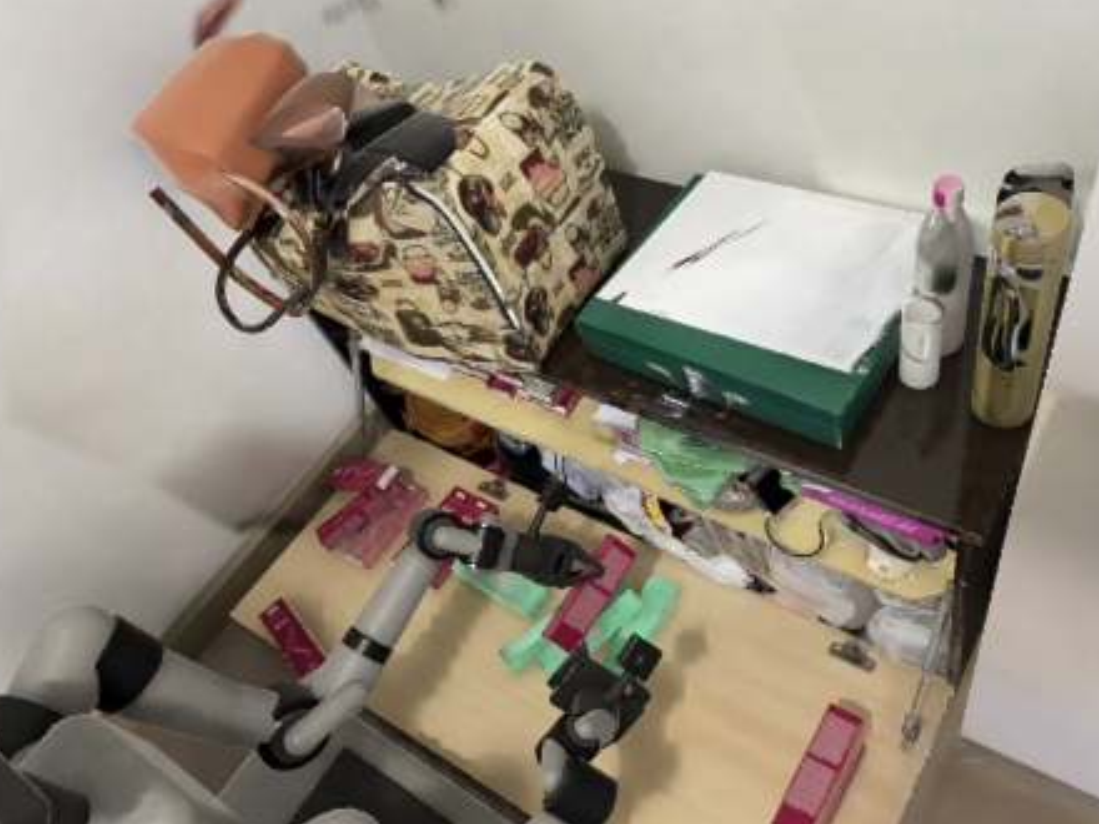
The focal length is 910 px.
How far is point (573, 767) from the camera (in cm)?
94.8
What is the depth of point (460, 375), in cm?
156.0
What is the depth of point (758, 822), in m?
1.227
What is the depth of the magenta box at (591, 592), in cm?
127.0
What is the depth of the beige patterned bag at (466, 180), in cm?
115.9
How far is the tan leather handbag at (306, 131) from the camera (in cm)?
103.0
